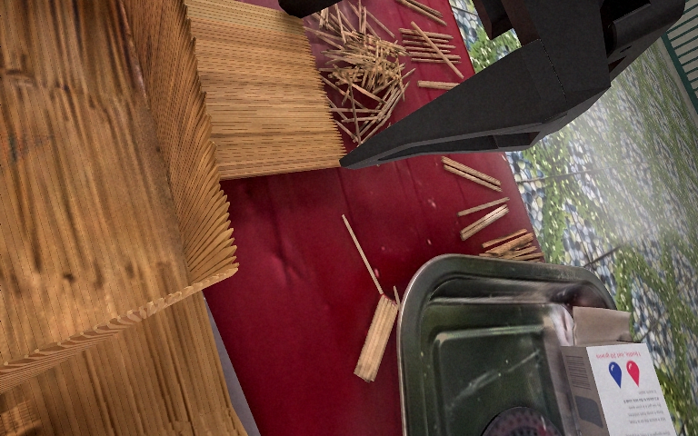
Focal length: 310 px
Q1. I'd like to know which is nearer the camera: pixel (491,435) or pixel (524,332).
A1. pixel (491,435)

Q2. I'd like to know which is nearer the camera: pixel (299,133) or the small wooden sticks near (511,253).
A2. pixel (299,133)

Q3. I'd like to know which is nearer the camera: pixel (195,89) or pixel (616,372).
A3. pixel (195,89)

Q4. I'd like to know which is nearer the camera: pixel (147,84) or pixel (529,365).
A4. pixel (147,84)

